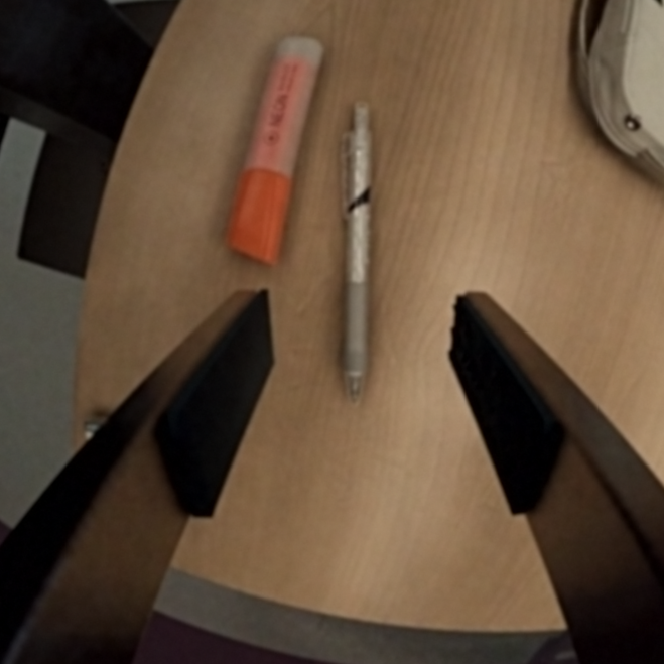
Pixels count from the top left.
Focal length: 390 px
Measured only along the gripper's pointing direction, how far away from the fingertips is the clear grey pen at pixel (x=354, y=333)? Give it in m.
0.075
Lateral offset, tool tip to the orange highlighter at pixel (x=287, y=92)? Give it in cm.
left: 3.5
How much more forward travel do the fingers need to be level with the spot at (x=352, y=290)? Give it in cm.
8.0
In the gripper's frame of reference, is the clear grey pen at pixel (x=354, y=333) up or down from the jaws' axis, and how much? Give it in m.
down: 0.033
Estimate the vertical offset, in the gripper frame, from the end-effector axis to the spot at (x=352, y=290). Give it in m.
down: 0.015
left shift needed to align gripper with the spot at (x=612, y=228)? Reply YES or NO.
NO
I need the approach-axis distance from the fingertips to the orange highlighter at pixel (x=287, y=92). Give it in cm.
10.1
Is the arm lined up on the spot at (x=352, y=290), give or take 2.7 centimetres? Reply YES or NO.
YES
